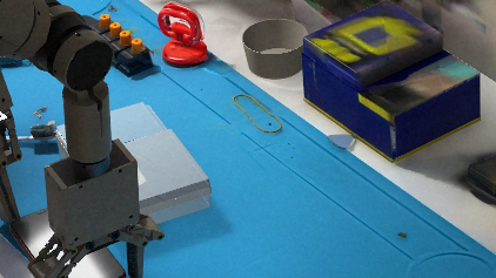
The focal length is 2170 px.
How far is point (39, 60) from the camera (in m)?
2.003
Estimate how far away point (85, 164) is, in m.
2.065
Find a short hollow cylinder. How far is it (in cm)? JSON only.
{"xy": [282, 39], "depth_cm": 255.2}
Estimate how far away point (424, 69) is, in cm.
238.8
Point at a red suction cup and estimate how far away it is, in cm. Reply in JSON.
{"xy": [188, 27], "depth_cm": 252.4}
